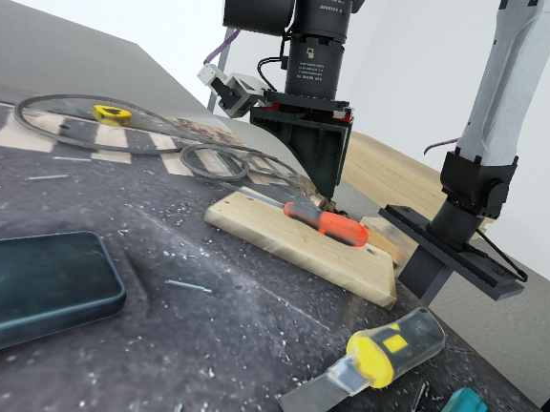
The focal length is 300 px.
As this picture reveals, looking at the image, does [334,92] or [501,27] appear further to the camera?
[501,27]

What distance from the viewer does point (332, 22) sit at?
28.5cm

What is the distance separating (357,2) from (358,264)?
0.275m

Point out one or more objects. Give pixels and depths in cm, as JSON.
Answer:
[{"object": "short wooden block", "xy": [345, 260], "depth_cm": 33.4}, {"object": "yellow tape measure", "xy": [100, 112], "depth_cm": 50.1}, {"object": "black phone", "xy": [11, 284], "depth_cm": 18.3}, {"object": "orange grey screwdriver", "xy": [342, 227], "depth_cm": 35.5}]

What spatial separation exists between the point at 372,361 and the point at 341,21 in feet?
0.975

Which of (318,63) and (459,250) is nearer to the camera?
(318,63)

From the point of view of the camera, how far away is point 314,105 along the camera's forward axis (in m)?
0.301

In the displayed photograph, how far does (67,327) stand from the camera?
17.9cm

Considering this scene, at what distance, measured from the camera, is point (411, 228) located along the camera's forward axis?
0.509m

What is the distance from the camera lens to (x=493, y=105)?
380 mm

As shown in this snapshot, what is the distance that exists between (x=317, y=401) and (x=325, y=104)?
24.9cm

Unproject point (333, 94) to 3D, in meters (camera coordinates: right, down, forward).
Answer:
(0.063, -0.118, 0.320)

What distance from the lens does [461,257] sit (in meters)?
0.440

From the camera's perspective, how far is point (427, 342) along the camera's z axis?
0.814 feet

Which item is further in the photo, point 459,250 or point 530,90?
point 459,250

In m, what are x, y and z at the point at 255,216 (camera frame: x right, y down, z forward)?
(-0.022, 0.013, 0.354)

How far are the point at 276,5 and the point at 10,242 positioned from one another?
0.279 meters

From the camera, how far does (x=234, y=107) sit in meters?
0.357
